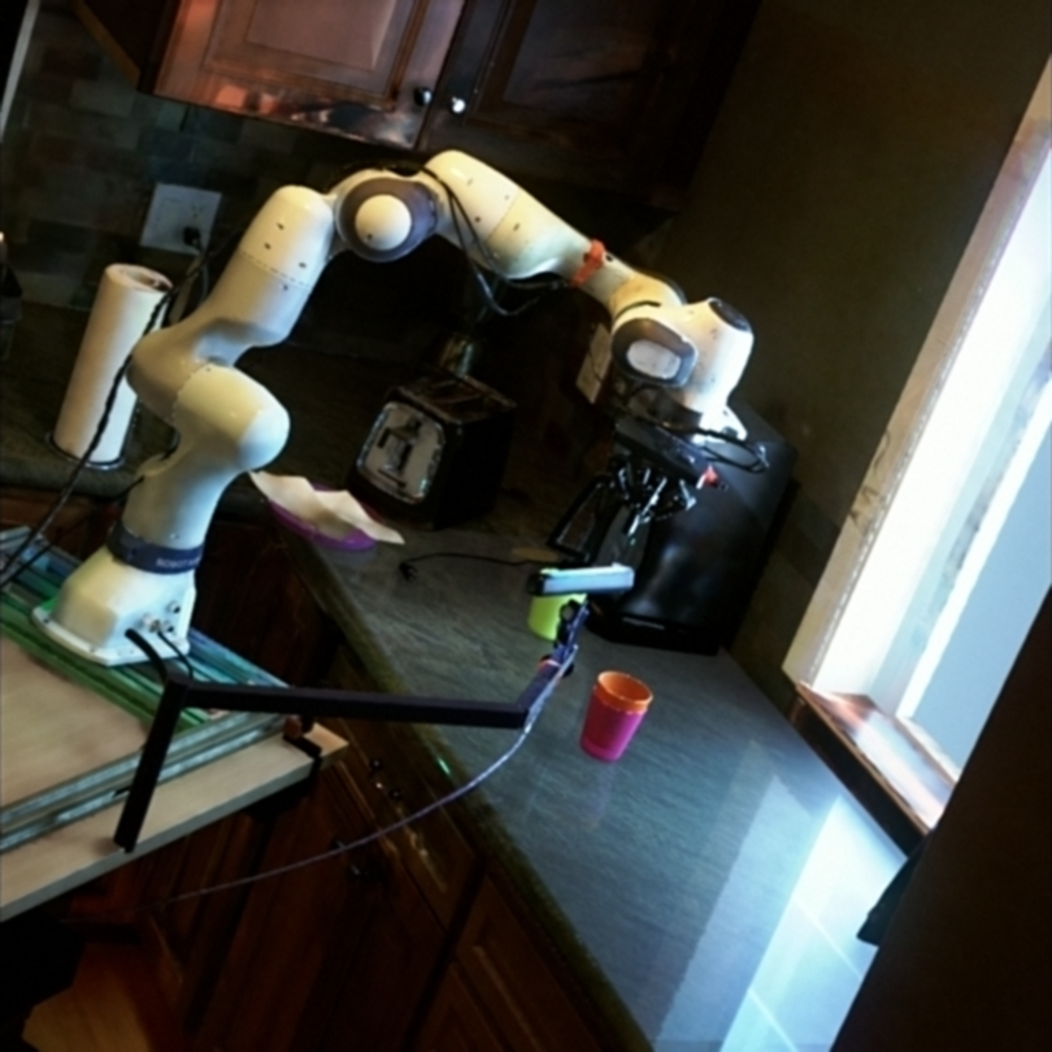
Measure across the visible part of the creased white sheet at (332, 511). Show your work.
True size ≈ 23.9 cm
Endpoints: (253, 480), (402, 539)
Apparent size = √((402 - 253)² + (539 - 480)²) = 160 px
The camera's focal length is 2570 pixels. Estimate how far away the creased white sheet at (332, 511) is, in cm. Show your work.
Distance = focal length · true size / apparent size = 2570 · 23.9 / 160 = 383.9 cm
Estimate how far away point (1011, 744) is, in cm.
227.3
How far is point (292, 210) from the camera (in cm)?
324.7
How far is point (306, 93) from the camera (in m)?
3.82
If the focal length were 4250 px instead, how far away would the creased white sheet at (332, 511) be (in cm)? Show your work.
Distance = focal length · true size / apparent size = 4250 · 23.9 / 160 = 634.8 cm
